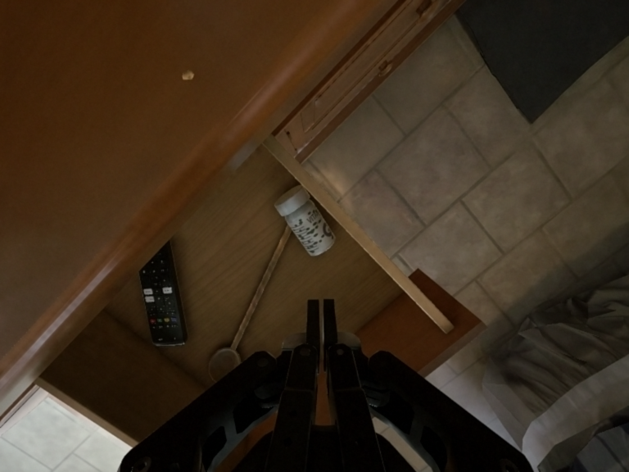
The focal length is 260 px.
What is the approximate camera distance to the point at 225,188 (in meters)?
0.33

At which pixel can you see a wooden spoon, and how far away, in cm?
(222,356), 37.6 cm

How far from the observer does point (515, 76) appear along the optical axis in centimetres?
87.0

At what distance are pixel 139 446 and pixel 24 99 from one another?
0.388ft

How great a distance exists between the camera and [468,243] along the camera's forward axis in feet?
3.29

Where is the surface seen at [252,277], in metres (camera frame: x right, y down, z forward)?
(-0.085, 0.057, 0.353)

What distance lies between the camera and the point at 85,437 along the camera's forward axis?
46.33 inches

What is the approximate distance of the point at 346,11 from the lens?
0.08 m

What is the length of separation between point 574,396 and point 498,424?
495 mm

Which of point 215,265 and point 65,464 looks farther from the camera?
point 65,464

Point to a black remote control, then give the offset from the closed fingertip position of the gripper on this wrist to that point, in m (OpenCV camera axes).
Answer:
(158, 270), offset (-0.202, -0.004, 0.163)

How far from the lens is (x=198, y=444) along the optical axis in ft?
0.28

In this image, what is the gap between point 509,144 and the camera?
0.92m

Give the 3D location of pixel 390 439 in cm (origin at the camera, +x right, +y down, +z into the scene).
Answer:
(35.5, 95.3, 120.3)

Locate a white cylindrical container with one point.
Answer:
(313, 242)

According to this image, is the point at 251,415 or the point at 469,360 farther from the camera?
the point at 469,360

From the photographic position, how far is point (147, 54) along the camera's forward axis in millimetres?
81

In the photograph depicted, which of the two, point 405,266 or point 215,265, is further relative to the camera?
point 405,266

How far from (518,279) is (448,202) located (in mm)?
447

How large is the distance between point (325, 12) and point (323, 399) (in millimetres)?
366
